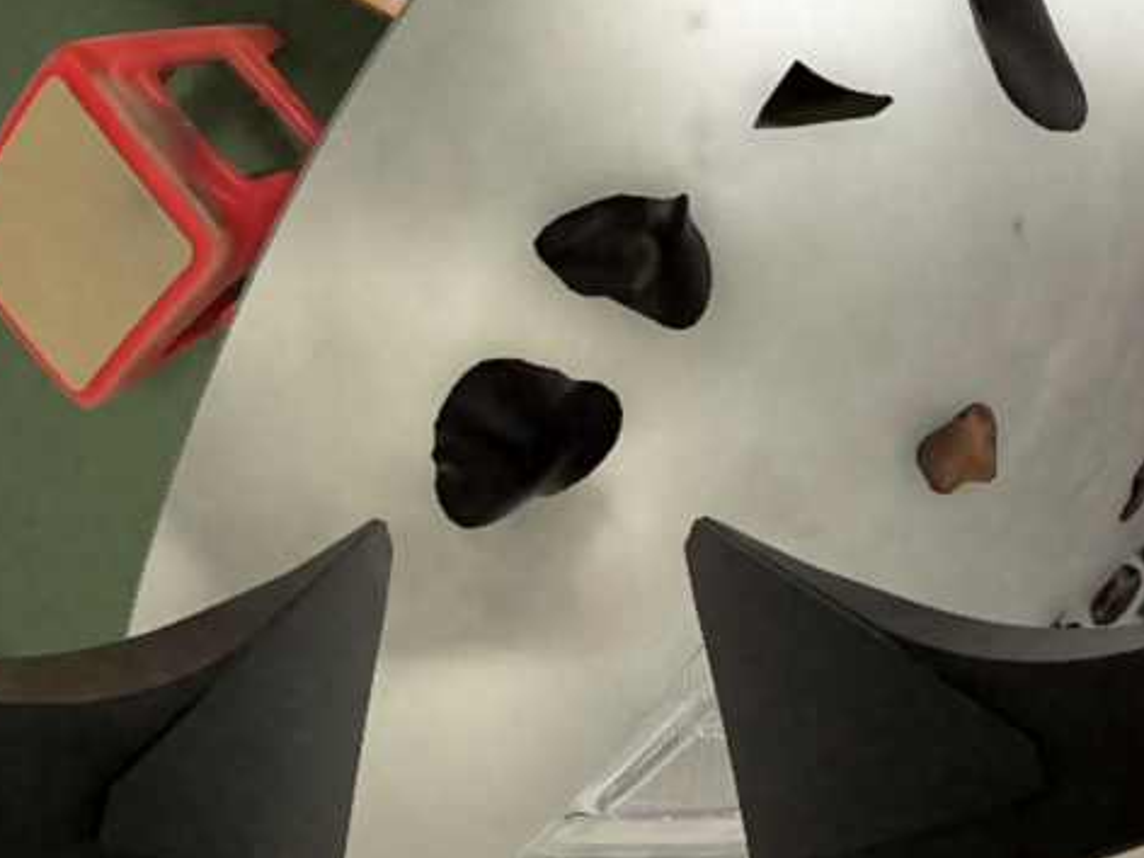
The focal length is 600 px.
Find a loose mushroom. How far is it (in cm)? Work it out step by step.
Location: (478, 427)
Edge pixels: (436, 466), (605, 386)
Apparent size = sqrt((605 - 436)^2 + (466 - 386)^2) = 187 px
Actual size ≈ 4.5 cm
Distance = focal length * actual size / apparent size = 600 * 4.5 / 187 = 14.4 cm
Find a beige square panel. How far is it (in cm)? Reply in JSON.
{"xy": [59, 214], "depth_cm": 40.8}
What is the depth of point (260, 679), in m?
0.056
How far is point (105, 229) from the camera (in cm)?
41.8
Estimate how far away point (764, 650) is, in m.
0.082
